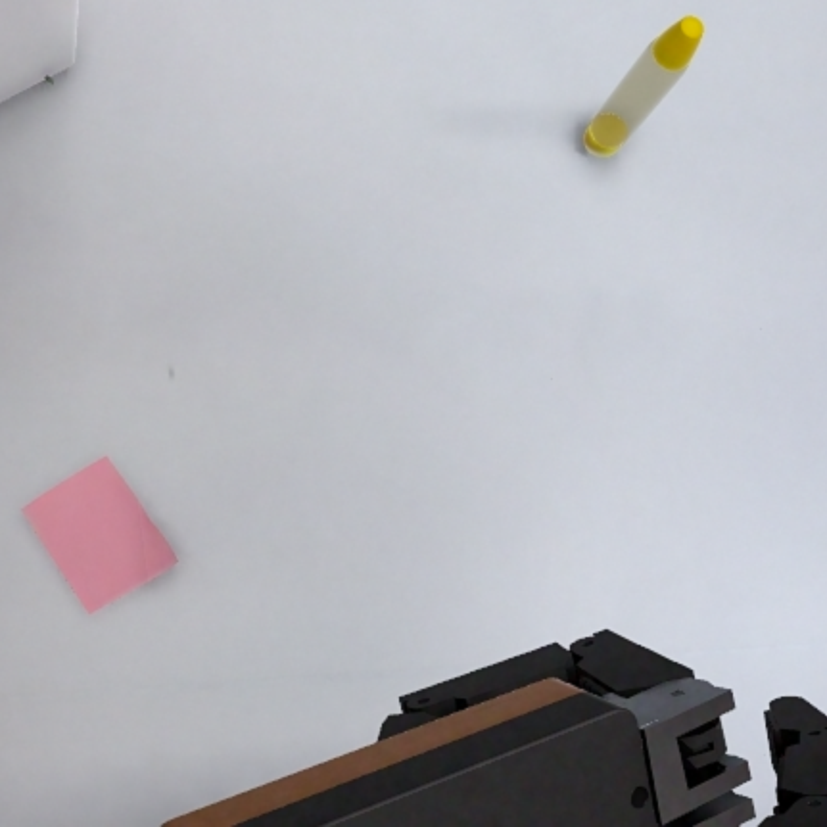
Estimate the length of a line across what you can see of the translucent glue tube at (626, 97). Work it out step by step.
Real size ≈ 2.3 cm
Opposite edges: (615, 88), (648, 115)
Size in the image = √((648 − 615)² + (115 − 88)²) = 43 px
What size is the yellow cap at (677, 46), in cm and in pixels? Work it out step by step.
Real size ≈ 3.0 cm
Opposite edges: (660, 64), (702, 22)
Size in the image = √((702 − 660)² + (64 − 22)²) = 59 px
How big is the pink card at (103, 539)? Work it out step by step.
Real size ≈ 6.5 cm
Opposite edges: (63, 479), (135, 588)
Size in the image = √((135 − 63)² + (588 − 479)²) = 131 px
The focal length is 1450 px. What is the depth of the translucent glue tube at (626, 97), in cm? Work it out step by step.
Distance = focal length × real size ÷ size in the image = 1450 × 2.3 ÷ 43 = 77.6 cm
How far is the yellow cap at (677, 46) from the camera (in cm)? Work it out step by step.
Distance = focal length × real size ÷ size in the image = 1450 × 3.0 ÷ 59 = 73.7 cm
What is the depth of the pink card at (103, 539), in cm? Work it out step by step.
Distance = focal length × real size ÷ size in the image = 1450 × 6.5 ÷ 131 = 71.9 cm
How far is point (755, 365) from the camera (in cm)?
82.2
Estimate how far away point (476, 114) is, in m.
0.834
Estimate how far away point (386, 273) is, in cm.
79.5
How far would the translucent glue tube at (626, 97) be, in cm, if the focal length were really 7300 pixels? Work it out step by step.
Distance = focal length × real size ÷ size in the image = 7300 × 2.3 ÷ 43 = 390.5 cm
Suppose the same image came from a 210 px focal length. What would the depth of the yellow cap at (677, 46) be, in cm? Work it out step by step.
Distance = focal length × real size ÷ size in the image = 210 × 3.0 ÷ 59 = 10.7 cm
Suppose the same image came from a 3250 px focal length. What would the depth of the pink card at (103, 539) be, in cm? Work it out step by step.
Distance = focal length × real size ÷ size in the image = 3250 × 6.5 ÷ 131 = 161.3 cm
